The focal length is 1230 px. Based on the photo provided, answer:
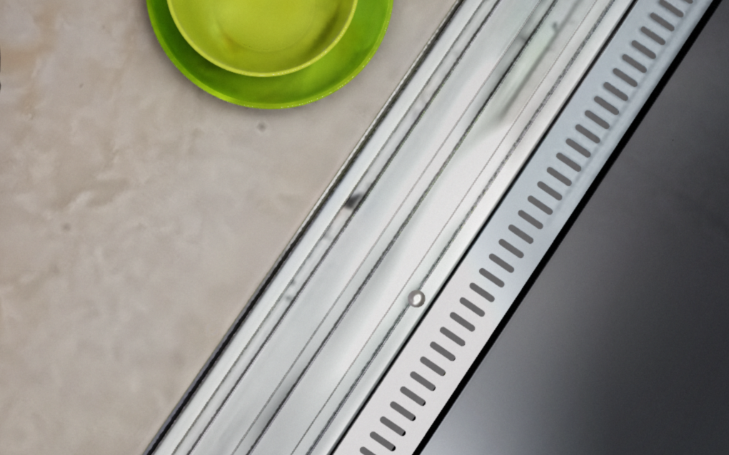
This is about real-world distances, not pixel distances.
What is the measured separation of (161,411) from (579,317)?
0.263 m

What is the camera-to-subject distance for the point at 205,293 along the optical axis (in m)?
0.759

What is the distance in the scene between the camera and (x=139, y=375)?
75.3 cm

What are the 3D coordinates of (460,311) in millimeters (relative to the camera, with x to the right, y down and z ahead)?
(59, 52, 762)

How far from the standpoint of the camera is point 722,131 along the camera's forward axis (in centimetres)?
77.6

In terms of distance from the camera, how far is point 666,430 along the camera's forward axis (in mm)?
758

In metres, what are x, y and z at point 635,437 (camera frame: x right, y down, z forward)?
(0.168, 0.130, 0.757)

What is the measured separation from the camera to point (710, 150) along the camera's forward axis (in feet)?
2.542

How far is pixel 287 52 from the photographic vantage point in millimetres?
763

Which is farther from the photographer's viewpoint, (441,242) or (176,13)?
(441,242)

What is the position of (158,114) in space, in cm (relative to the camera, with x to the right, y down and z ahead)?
(-12.8, -7.0, 76.7)

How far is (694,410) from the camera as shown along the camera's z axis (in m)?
0.760

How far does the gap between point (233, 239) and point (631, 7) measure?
29.8cm

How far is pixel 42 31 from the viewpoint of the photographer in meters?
0.768

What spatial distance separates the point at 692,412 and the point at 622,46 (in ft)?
0.772

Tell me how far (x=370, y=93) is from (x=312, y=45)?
4.7cm

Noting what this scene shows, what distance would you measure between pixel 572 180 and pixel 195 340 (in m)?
0.256

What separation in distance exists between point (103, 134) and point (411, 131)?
0.191 metres

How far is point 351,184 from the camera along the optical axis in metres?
0.768
